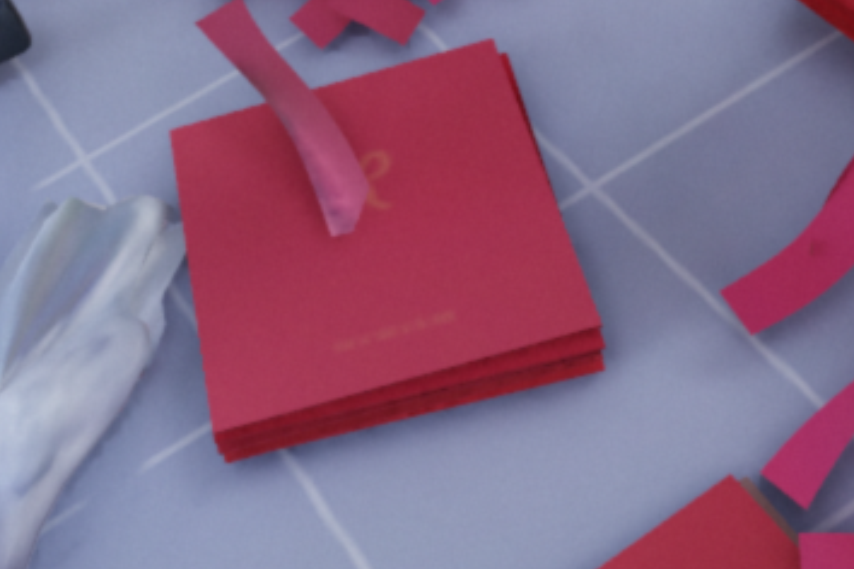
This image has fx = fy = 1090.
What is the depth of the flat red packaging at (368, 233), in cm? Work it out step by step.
Actual size ≈ 13.9 cm
Opposite edges: (191, 284), (547, 182)
Size in pixels = √((547 - 191)² + (284 - 182)²) = 370 px
Depth = focal length · actual size / size in pixels = 1090 · 13.9 / 370 = 40.9 cm
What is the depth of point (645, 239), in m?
0.42
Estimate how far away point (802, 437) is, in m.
0.35
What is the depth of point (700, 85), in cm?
45.3
